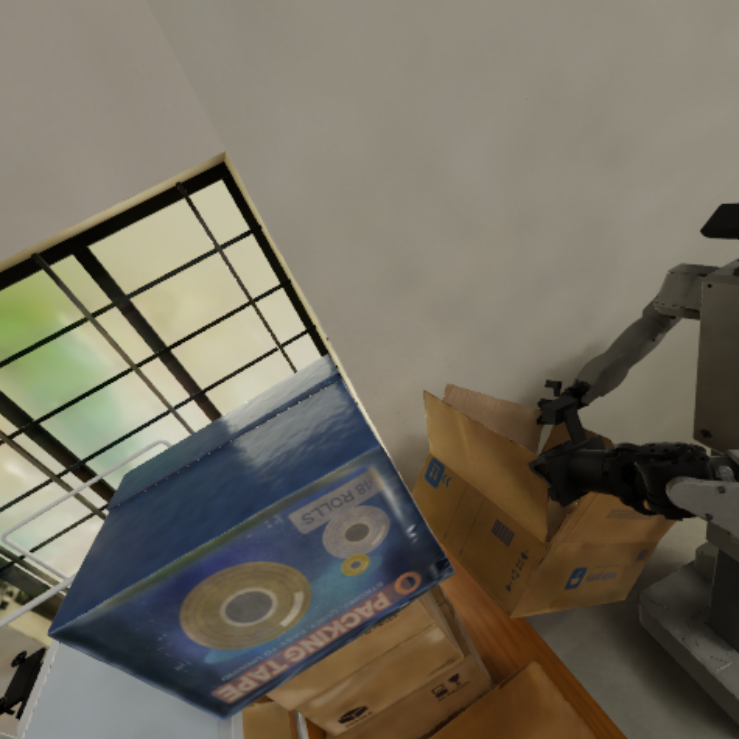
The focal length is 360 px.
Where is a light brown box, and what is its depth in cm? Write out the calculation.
Pixel: (414, 668)
Opposite edges: (325, 731), (448, 623)
Apparent span = sqrt((448 - 325)^2 + (731 - 623)^2) = 164 px
Physical span ≈ 31.5 cm
Distance from the camera = focal length * physical span / apparent span = 360 * 31.5 / 164 = 69.1 cm
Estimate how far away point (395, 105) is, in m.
0.92
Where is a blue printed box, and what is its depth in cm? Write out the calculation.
Pixel: (248, 520)
Opposite edges: (82, 653), (395, 465)
Apparent span = sqrt((395 - 82)^2 + (653 - 465)^2) = 365 px
Physical span ≈ 40.1 cm
Distance from the camera = focal length * physical span / apparent span = 360 * 40.1 / 365 = 39.6 cm
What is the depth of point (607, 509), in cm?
67.2
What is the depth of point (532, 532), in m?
0.67
